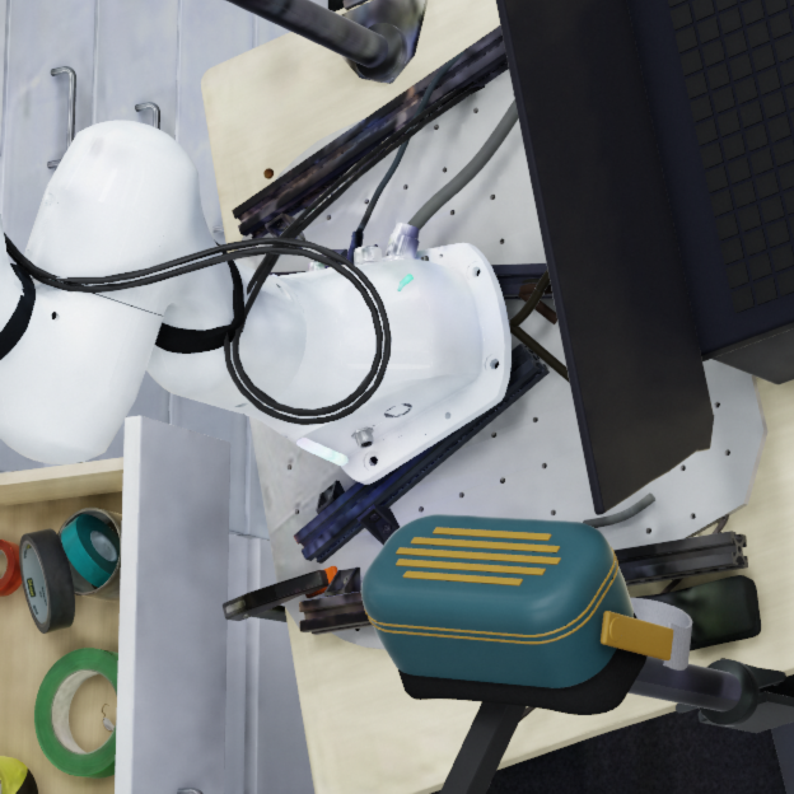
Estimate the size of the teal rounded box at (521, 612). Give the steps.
Actual size ~ 22.9 cm
Opposite edges: (361, 597), (692, 629)
Size in the image = sqrt((692 - 361)**2 + (629 - 597)**2) = 333 px
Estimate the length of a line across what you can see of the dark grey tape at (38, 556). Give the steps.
Actual size ~ 9.3 cm
Opposite edges: (36, 531), (58, 629)
Size in the image = sqrt((58 - 36)**2 + (629 - 531)**2) = 100 px
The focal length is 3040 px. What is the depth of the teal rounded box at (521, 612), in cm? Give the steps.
Distance = focal length * actual size / size in the image = 3040 * 22.9 / 333 = 209.1 cm
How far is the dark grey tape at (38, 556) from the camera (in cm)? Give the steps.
Distance = focal length * actual size / size in the image = 3040 * 9.3 / 100 = 282.7 cm
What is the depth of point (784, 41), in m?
2.21
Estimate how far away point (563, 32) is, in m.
2.18
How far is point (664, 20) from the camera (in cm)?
227.5
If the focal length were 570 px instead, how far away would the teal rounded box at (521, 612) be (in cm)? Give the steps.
Distance = focal length * actual size / size in the image = 570 * 22.9 / 333 = 39.2 cm
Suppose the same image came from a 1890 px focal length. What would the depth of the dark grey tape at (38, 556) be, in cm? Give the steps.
Distance = focal length * actual size / size in the image = 1890 * 9.3 / 100 = 175.8 cm
